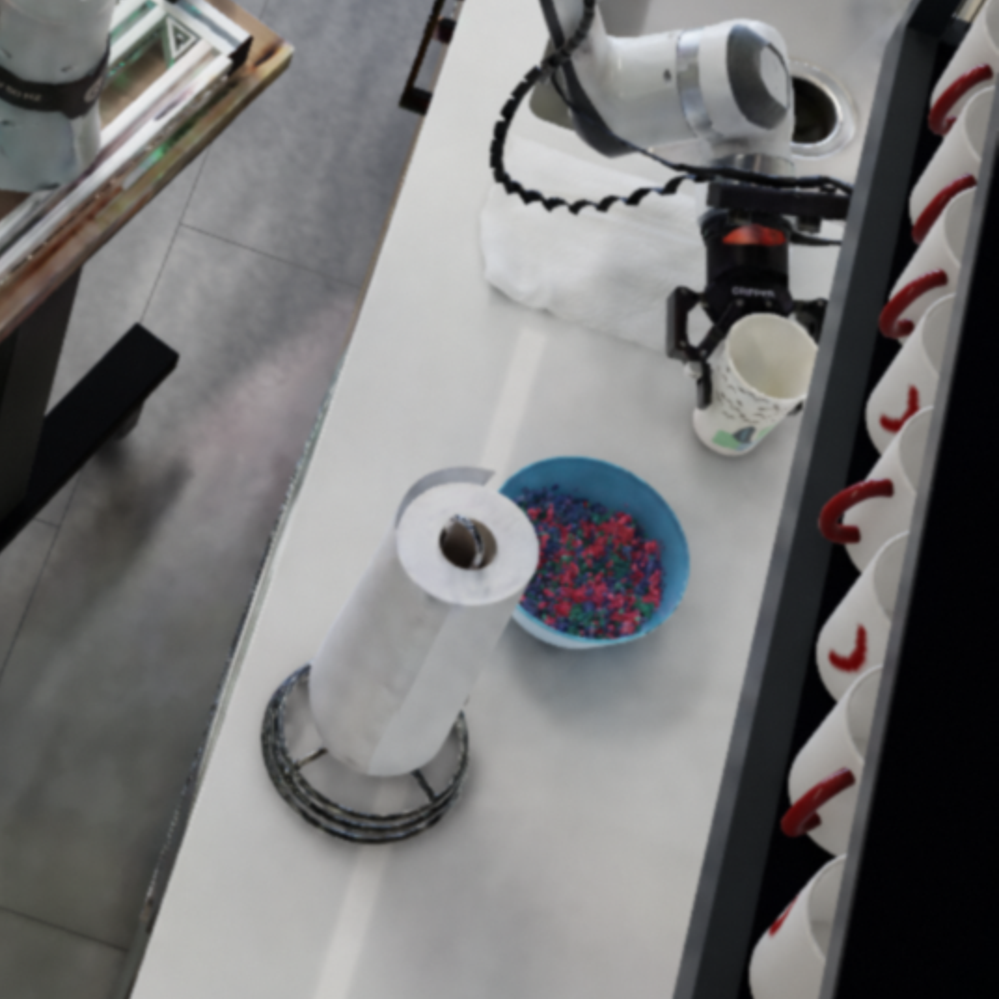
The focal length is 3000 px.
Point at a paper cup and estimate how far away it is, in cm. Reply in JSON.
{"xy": [761, 369], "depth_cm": 261.8}
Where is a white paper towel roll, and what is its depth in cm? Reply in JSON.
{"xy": [369, 655], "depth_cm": 221.7}
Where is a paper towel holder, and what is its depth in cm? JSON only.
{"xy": [435, 813], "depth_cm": 236.7}
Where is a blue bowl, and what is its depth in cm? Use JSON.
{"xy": [636, 492], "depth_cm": 252.0}
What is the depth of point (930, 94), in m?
2.008
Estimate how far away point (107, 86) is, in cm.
284.1
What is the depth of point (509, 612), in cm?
216.0
